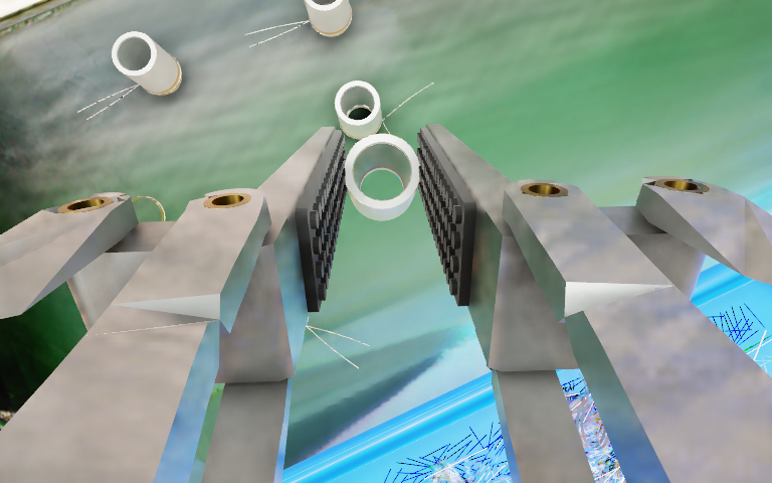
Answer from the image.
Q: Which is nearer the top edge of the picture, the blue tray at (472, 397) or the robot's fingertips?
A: The robot's fingertips are nearer the top of the picture than the blue tray at (472, 397).
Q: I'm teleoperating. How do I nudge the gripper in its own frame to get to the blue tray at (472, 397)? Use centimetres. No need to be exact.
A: The gripper should go 4 centimetres right, 12 centimetres down and 1 centimetre forward.
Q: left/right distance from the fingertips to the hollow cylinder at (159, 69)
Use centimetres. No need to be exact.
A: Something like 12 centimetres left.
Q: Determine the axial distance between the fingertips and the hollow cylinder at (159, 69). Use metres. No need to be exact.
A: Something like 0.12 metres.
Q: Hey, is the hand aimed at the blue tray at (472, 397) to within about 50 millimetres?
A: No.
